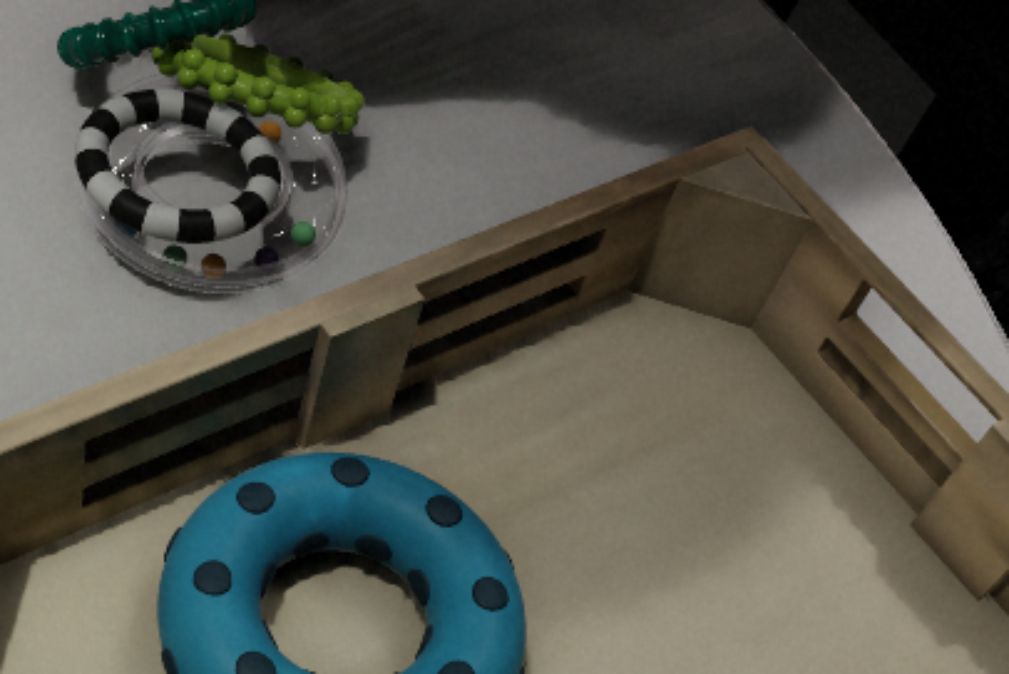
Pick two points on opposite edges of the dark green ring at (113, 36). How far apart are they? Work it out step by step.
Actual size ≈ 6.3 cm
Edges: (57, 53), (255, 3)
Apparent size = √((255 − 57)² + (53 − 3)²) = 204 px
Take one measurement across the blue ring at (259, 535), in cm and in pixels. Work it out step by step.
Actual size ≈ 9.5 cm
Edges: (156, 621), (526, 621)
Apparent size = 526 − 156 = 370 px
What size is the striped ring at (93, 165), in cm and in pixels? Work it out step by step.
Actual size ≈ 6.0 cm
Edges: (77, 166), (280, 166)
Apparent size = 280 − 77 = 203 px
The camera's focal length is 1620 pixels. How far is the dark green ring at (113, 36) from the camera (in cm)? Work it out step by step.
Depth = focal length × actual size ÷ apparent size = 1620 × 6.3 ÷ 204 = 50.0 cm
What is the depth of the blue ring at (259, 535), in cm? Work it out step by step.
Depth = focal length × actual size ÷ apparent size = 1620 × 9.5 ÷ 370 = 41.6 cm
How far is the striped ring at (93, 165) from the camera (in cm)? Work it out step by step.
Depth = focal length × actual size ÷ apparent size = 1620 × 6.0 ÷ 203 = 47.9 cm
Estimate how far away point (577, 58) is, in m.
0.586
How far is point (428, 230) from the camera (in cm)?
52.6
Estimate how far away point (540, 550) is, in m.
0.465
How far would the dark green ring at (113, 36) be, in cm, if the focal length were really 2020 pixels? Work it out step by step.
Depth = focal length × actual size ÷ apparent size = 2020 × 6.3 ÷ 204 = 62.4 cm
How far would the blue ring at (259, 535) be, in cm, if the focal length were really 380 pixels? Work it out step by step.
Depth = focal length × actual size ÷ apparent size = 380 × 9.5 ÷ 370 = 9.8 cm
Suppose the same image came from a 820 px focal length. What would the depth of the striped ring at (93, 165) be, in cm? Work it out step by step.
Depth = focal length × actual size ÷ apparent size = 820 × 6.0 ÷ 203 = 24.2 cm
